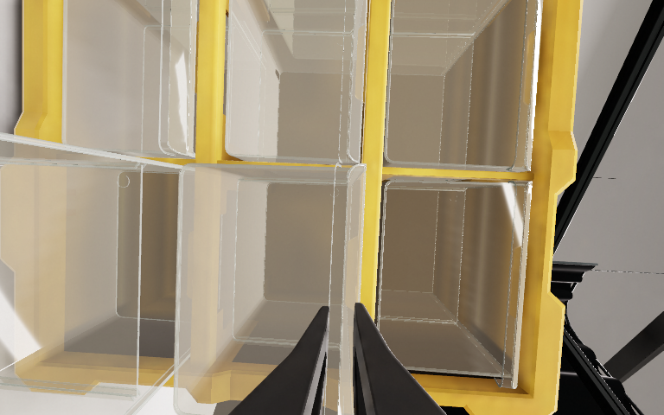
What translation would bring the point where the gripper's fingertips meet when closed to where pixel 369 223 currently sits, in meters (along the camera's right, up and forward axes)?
(0.017, 0.034, 0.045)

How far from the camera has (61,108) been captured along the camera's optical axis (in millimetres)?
164

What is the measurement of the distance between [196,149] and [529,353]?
215 millimetres

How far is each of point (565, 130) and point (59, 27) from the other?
0.946 feet

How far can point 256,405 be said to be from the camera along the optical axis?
0.055 metres

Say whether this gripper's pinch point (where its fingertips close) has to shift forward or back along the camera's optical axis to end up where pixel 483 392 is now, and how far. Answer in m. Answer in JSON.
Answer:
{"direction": "forward", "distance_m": 0.041}

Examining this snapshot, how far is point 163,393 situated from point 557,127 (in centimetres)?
43.5

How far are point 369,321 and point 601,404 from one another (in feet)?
4.816

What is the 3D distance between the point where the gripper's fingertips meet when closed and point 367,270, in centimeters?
4.9

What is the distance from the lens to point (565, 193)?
3.905 feet

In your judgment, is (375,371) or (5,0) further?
(5,0)

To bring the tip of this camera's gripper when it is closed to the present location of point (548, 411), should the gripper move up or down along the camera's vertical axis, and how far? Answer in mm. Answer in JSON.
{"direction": "down", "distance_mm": 66}

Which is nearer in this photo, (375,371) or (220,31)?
(375,371)

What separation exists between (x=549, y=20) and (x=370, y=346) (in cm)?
18.8

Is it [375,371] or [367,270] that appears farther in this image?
[367,270]

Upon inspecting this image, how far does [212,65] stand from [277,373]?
0.157 m

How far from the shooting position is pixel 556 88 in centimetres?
14.6

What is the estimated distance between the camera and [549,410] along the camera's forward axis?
0.149m

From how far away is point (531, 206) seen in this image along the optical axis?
0.507ft

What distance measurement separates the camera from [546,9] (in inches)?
5.89

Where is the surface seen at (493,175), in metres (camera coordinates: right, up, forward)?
(0.089, 0.017, 0.154)

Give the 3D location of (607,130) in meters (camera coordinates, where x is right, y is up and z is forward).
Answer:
(1.022, 0.284, 1.031)

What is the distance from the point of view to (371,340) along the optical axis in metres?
0.077

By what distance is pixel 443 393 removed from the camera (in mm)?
150

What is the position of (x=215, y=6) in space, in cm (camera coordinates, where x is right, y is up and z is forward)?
(-6.4, 11.0, 15.3)
